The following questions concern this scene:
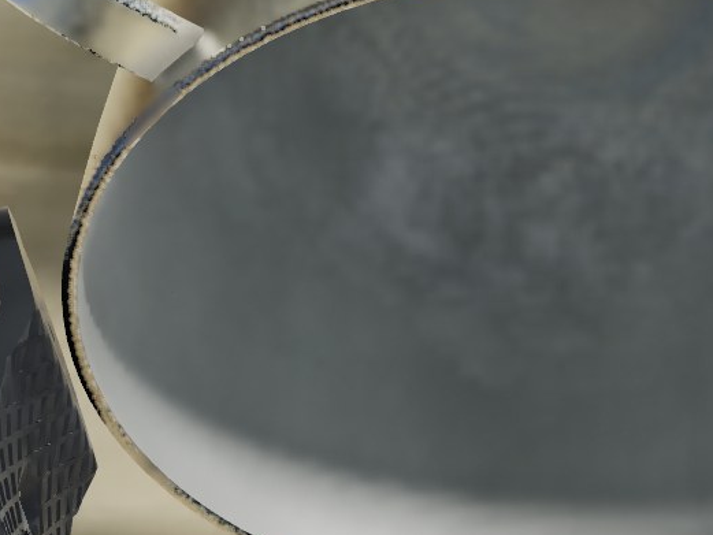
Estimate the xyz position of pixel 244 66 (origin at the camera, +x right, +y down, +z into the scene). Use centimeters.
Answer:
(-1.2, -2.1, 15.6)

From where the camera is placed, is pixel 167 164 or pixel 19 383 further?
pixel 167 164

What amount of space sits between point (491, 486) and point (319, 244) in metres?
0.033

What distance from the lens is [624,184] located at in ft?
0.561

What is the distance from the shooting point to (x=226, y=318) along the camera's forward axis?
153 millimetres

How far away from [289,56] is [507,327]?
40 millimetres

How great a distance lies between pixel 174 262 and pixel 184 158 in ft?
0.036

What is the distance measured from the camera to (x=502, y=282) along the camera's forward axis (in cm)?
17.3

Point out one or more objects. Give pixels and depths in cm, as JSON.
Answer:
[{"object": "shiny metal container", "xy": [615, 252], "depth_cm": 17.1}]

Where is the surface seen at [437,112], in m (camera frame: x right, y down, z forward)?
(0.009, -0.018, 0.171)

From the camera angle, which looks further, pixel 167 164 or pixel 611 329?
pixel 611 329

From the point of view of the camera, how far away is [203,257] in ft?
0.499

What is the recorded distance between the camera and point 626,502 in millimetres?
155

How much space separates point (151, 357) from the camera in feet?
0.454

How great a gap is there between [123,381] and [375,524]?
1.34 inches

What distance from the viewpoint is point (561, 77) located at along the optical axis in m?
0.168

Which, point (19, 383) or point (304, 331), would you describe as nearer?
point (19, 383)

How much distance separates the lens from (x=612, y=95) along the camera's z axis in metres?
0.169
